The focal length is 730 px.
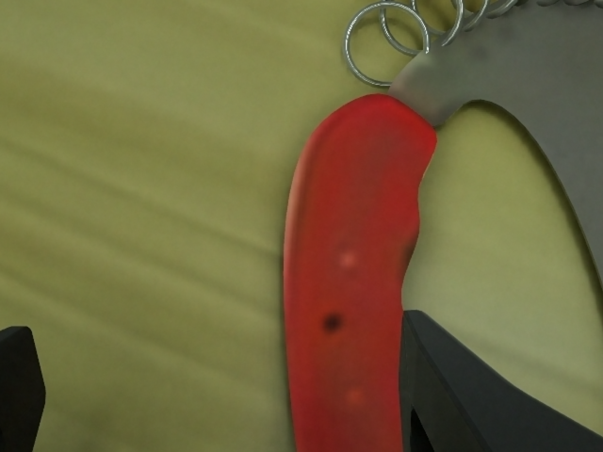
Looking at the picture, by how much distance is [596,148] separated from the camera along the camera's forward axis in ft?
0.62

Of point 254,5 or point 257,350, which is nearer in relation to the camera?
point 257,350

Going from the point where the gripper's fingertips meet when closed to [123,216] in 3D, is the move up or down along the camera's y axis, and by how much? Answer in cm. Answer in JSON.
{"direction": "up", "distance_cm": 2.2}

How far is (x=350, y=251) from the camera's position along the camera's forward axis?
18.0 centimetres

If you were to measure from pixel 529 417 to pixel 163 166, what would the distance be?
0.15m

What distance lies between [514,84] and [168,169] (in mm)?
97

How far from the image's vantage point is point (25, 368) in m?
0.11

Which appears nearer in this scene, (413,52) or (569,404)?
(569,404)

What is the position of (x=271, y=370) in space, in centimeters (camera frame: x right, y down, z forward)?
(-0.7, 3.6, 18.2)

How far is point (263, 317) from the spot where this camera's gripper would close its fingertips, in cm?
7.5

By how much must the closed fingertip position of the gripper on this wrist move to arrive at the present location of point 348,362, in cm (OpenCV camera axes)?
(2.4, 1.3, 6.1)

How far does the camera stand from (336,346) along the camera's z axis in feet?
0.57

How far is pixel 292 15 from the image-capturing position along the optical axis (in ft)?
0.69

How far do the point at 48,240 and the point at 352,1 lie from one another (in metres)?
0.11

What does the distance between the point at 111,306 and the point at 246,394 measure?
41mm

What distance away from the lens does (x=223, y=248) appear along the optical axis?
191 millimetres

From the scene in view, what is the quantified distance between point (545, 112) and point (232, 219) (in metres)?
0.09

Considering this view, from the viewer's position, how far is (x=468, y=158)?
19.6 cm

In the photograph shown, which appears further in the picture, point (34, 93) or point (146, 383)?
point (34, 93)

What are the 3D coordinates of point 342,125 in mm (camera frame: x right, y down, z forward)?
(11, -26, 190)

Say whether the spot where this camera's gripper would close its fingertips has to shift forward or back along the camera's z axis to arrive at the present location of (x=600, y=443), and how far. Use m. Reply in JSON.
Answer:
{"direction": "back", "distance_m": 0.052}

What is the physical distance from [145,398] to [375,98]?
9.6cm

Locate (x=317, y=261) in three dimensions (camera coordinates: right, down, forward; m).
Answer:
(0.004, 0.009, 0.179)

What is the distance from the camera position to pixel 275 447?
0.18 metres

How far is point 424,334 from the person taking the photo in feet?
0.30
